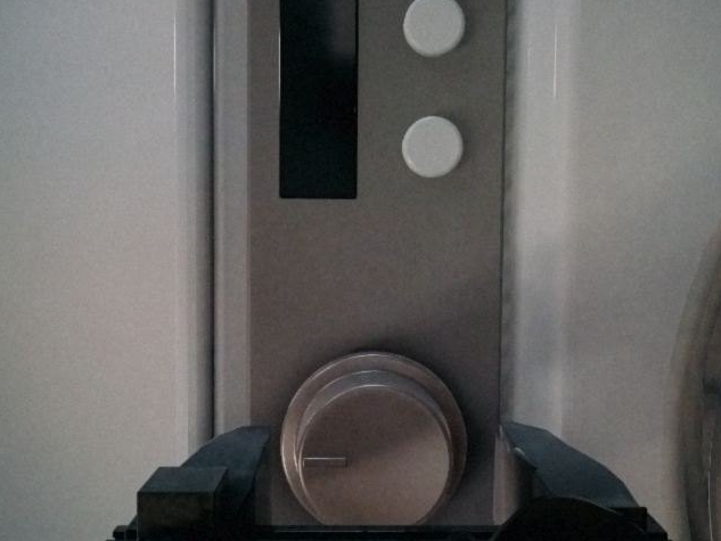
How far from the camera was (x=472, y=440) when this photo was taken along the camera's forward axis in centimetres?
20.4

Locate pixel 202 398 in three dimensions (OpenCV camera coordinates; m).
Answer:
(-0.043, 0.035, 0.203)

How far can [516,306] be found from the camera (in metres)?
0.205

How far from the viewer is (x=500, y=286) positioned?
0.202 m

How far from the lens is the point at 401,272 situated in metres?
0.201

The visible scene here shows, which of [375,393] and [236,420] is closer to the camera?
[375,393]

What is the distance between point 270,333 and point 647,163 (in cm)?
10.6

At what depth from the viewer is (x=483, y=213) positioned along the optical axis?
7.88 inches

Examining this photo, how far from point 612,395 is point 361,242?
0.246ft

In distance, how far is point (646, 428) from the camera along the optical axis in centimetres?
18.9

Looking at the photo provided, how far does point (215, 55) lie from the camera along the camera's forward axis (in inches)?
7.92

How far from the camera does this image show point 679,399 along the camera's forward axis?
7.45 inches

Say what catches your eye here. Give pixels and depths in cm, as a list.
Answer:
- washing machine dial (383, 433): 18.4 cm

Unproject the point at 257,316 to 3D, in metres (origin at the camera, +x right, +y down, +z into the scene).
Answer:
(-0.027, 0.012, 0.201)

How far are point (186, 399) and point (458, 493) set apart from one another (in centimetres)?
7.8

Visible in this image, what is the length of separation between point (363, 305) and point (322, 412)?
3.2 cm
